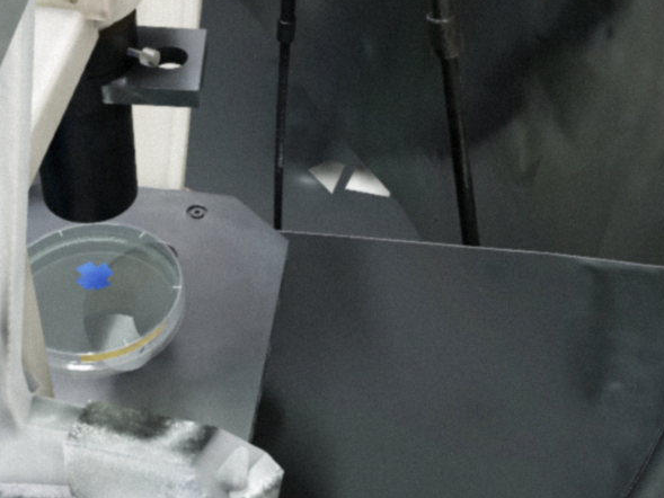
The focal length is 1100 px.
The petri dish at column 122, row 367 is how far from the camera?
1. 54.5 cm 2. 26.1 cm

1. 54.5 cm

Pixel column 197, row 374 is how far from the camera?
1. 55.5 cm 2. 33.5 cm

1. 55.5 cm

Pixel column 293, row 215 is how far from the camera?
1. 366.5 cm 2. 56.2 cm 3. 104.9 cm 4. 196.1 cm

4. 196.1 cm

